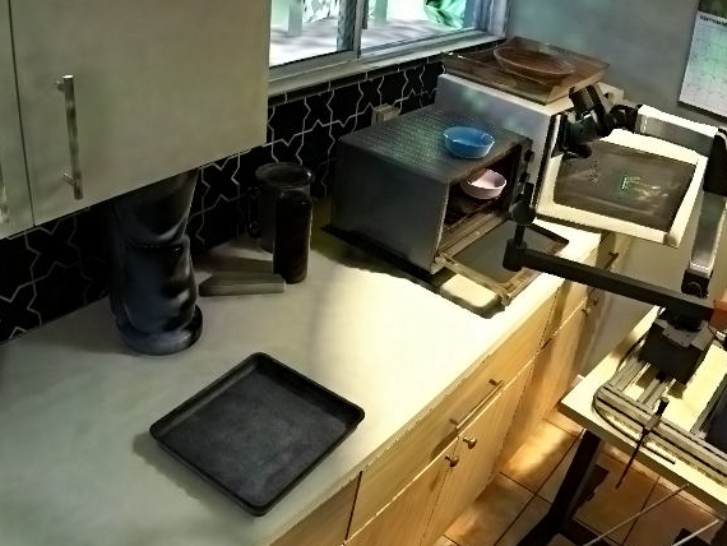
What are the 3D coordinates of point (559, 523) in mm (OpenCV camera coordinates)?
(620, 764, 1924)

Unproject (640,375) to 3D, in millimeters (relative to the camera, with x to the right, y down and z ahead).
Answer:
(682, 251, 1543)

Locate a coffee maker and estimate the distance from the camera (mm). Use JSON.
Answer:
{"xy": [161, 278], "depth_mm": 1123}

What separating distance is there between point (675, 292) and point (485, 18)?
180.5 cm

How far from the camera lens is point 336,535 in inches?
44.76

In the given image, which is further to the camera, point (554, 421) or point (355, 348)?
point (554, 421)

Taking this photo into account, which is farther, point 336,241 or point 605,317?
point 605,317

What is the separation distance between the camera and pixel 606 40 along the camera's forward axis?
2.098m

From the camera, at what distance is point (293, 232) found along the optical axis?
1.374 meters

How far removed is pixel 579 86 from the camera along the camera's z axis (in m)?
1.885

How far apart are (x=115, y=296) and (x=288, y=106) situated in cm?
63.3

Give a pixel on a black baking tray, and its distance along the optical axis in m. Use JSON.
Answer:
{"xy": [227, 426], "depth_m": 1.073}

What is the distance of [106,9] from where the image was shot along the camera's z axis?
0.666 m

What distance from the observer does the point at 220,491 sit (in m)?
0.957

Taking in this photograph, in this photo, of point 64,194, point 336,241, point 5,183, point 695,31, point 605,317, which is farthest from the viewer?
point 605,317

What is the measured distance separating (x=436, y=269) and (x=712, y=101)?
1.187 meters

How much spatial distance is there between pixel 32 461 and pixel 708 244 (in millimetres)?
1402

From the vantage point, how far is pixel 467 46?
83.63 inches

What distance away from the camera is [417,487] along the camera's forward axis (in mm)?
1405
